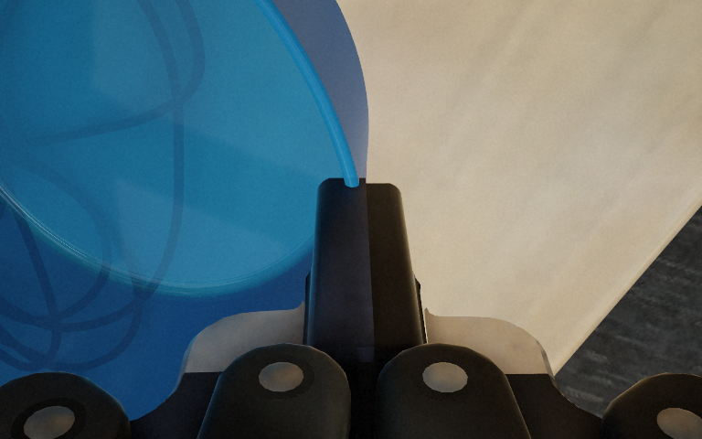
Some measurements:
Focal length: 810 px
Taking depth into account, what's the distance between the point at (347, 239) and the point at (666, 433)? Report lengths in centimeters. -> 4.2 centimeters or so.
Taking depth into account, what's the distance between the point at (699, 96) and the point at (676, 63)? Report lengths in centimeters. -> 1.4 centimeters or so.
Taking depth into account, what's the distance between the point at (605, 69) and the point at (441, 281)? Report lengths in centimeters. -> 10.4 centimeters or so.
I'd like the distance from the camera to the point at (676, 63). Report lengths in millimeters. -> 262 millimeters or so.
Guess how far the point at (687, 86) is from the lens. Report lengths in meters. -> It's 0.265 meters away.
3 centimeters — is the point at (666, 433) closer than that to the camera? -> No
